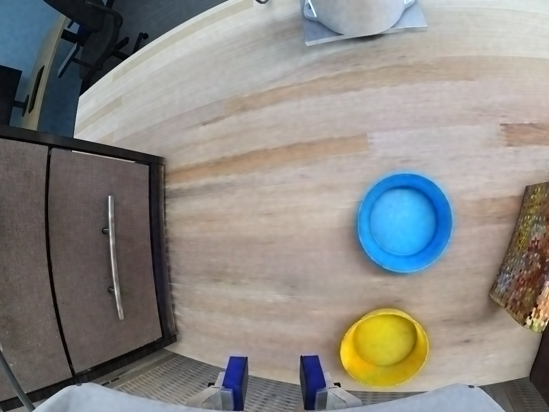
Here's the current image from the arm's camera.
From this vantage point, how far off is the spot at pixel <150, 230>, in centimeters? Number only.
=> 45.4
Give the depth of the yellow bowl at <385, 353> relative to the camera. Measure in centimeters. Number only.
=> 31.5
What's the camera's distance to the blue bowl at <413, 211>, in centimeters? Number only.
=> 31.0
How far do you reckon the yellow bowl at <385, 353> is from the spot at pixel <94, 348>, in centimeters? Number only.
=> 44.1
How far from the camera would you say the spot at pixel <49, 192> is, in centimeters? Number only.
=> 26.9
What's the distance from my viewpoint to the spot at pixel <134, 264>, in centimeters? Number only.
=> 40.5
hey which is further back, the spot at pixel <341, 410> or the spot at pixel <94, 348>
=> spot at pixel <94, 348>
